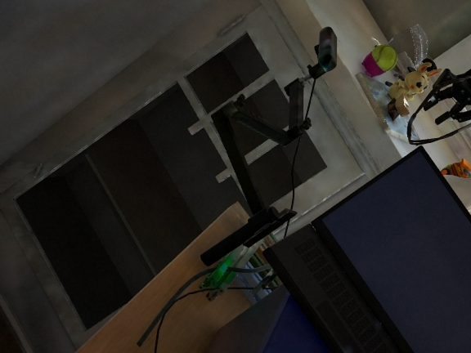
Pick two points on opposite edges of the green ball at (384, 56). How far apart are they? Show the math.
Physical span ≈ 6.2 cm
Edges: (375, 47), (394, 66)
Apparent span = √((394 − 375)² + (66 − 47)²) = 27 px
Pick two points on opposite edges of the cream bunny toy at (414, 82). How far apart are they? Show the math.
Physical span ≈ 5.5 cm
Edges: (408, 73), (422, 92)
Apparent span = √((422 − 408)² + (92 − 73)²) = 24 px
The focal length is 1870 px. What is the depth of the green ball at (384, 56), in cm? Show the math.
Depth = focal length × physical span ÷ apparent span = 1870 × 6.2 ÷ 27 = 429.4 cm
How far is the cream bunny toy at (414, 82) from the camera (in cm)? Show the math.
Depth = focal length × physical span ÷ apparent span = 1870 × 5.5 ÷ 24 = 428.5 cm
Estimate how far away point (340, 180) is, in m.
4.30
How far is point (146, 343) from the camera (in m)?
3.14
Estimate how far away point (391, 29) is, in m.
4.73
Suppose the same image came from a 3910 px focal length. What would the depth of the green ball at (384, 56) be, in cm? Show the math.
Depth = focal length × physical span ÷ apparent span = 3910 × 6.2 ÷ 27 = 897.9 cm
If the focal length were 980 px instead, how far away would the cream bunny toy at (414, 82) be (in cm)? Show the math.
Depth = focal length × physical span ÷ apparent span = 980 × 5.5 ÷ 24 = 224.6 cm
